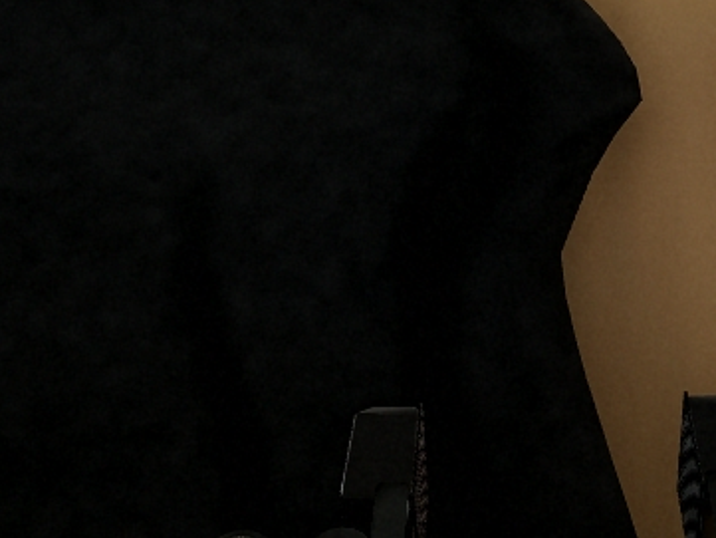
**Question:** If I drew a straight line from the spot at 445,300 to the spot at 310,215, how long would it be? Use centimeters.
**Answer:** around 2.6 centimeters

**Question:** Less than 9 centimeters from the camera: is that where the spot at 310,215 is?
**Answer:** no

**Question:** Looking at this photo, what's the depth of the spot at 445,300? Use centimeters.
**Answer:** around 20.3 centimeters

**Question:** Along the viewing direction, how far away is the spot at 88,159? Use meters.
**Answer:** around 0.225 meters

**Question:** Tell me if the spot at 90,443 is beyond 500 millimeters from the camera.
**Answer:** no

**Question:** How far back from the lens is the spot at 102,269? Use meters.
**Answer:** around 0.217 meters

